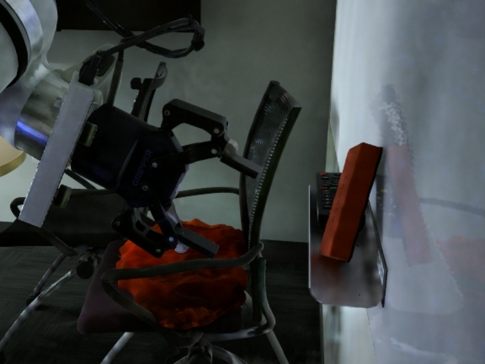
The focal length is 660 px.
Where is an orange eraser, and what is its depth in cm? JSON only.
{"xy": [348, 211], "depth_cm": 60.0}
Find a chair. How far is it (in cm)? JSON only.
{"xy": [112, 318], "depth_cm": 145.4}
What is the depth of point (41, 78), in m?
0.605
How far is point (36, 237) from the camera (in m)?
1.956
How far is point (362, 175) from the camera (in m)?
0.601
